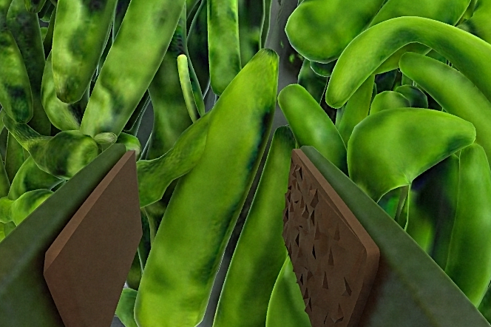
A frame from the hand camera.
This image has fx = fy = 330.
need to line the fingers up with the long green pepper at (78, 32), which way, left or right?

left

Operator question: is pixel (396, 5) to the gripper's left in this view?

No.

Identify whether the end effector should move up or down in the wrist image to point at pixel (396, 5).

up

What's the horizontal offset of pixel (483, 52) from the tool tip in this view? I need it in centimeters.

right: 12.7

Find the distance between the long green pepper at (78, 32) and the camera. I need it in centimeters. Digits only.

13.8

how much the gripper must go left-right, up-down and front-back for touching pixel (258, 281)? I need it in centimeters.

right: 2.4, down: 8.0 and forward: 6.3

Report the distance pixel (483, 52) lies ahead of the fingertips along the gripper's heading. I need it in centimeters. Digits only.

5.1

